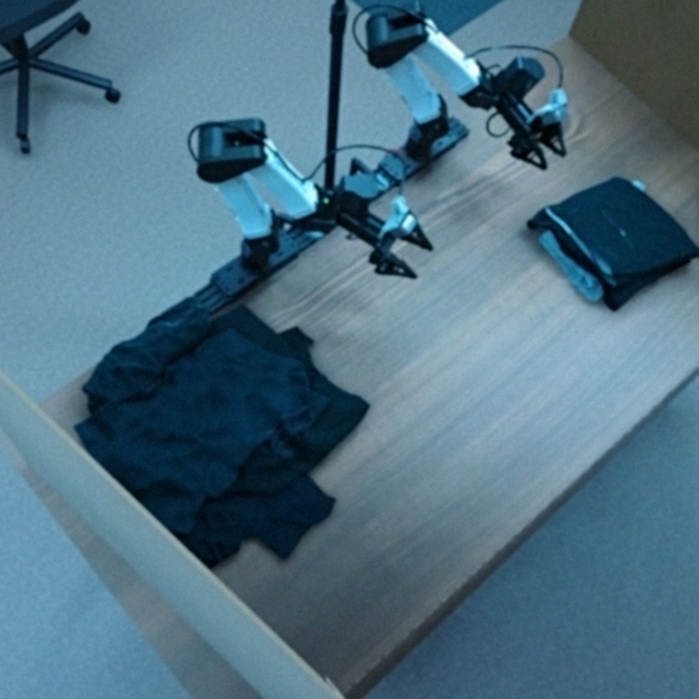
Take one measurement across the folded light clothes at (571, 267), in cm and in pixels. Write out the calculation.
True size ≈ 19.7 cm
Endpoints: (541, 236), (600, 297)
Size in the image = √((600 - 541)² + (297 - 236)²) = 85 px
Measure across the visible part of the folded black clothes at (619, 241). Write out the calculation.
True size ≈ 26.9 cm
Endpoints: (572, 194), (657, 279)
Size in the image = √((657 - 572)² + (279 - 194)²) = 120 px
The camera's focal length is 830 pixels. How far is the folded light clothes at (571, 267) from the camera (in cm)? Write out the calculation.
Depth = focal length × true size / size in the image = 830 × 19.7 / 85 = 192.4 cm
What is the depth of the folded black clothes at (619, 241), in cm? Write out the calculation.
Depth = focal length × true size / size in the image = 830 × 26.9 / 120 = 186.1 cm
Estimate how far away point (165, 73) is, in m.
3.07
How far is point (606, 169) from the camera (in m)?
2.00
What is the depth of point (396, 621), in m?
1.53
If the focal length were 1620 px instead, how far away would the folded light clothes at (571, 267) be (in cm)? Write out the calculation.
Depth = focal length × true size / size in the image = 1620 × 19.7 / 85 = 375.5 cm
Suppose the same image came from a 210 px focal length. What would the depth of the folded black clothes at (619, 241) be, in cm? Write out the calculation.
Depth = focal length × true size / size in the image = 210 × 26.9 / 120 = 47.1 cm
